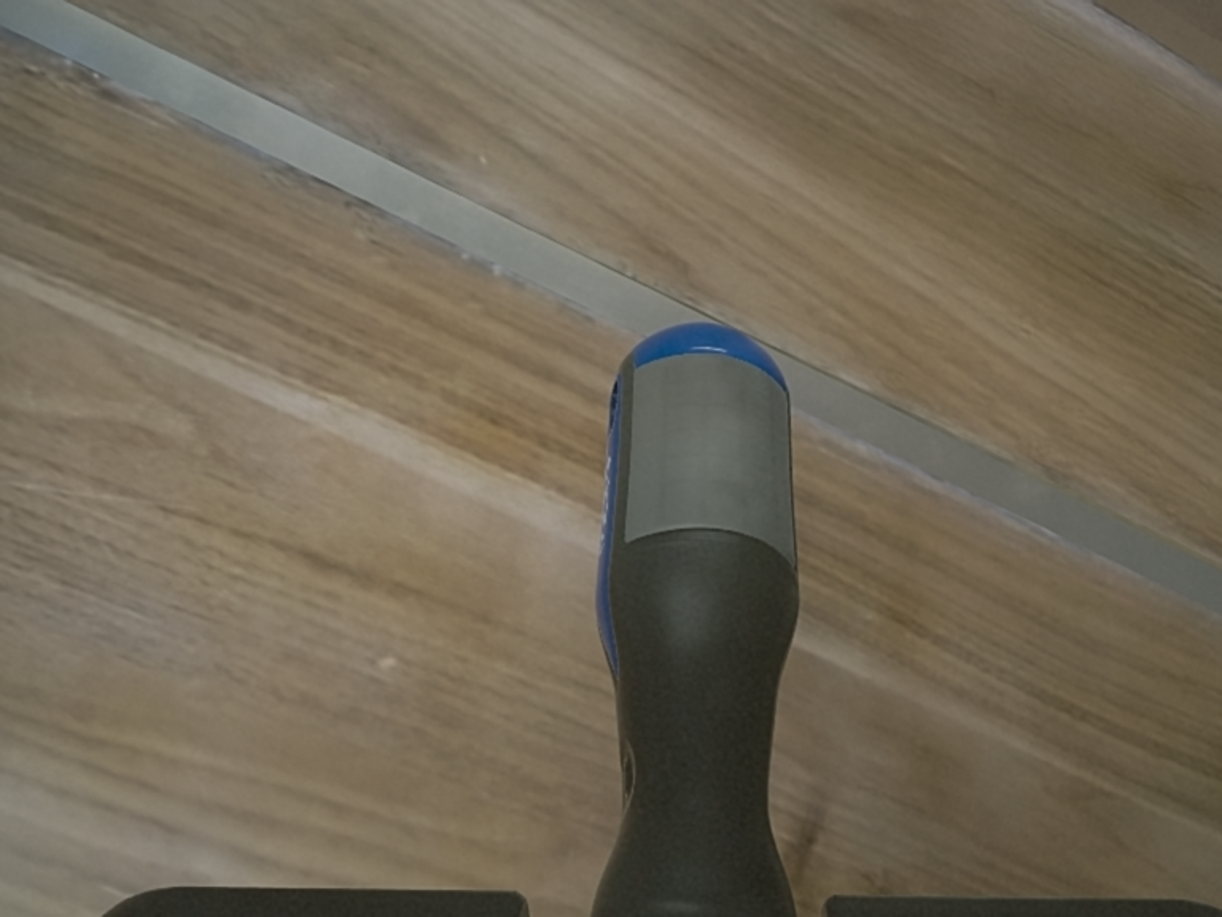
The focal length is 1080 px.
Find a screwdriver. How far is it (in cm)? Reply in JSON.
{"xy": [719, 483], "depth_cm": 17.4}
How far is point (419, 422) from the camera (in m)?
0.337
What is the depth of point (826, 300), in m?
0.404
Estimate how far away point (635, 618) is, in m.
0.165
